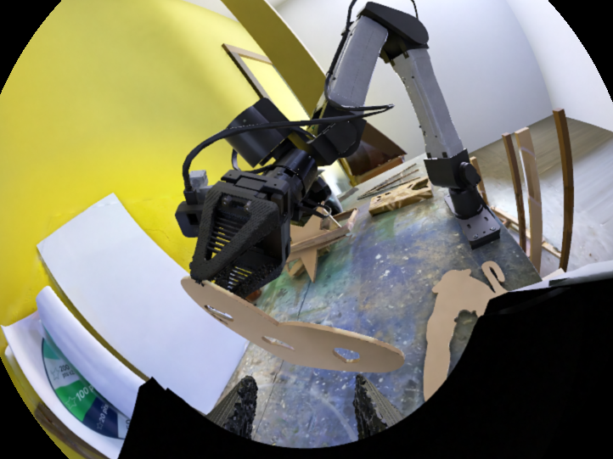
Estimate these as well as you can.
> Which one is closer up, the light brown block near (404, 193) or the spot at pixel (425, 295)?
The spot at pixel (425, 295) is the nearer one.
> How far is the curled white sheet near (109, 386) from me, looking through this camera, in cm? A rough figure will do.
I'd say 25 cm.
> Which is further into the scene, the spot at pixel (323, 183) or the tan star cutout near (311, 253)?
Looks like the tan star cutout near (311, 253).
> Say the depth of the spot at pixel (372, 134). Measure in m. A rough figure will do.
About 1.10 m from the camera.
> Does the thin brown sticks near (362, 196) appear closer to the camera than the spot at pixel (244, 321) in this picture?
no
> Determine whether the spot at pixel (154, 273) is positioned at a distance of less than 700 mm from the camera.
yes
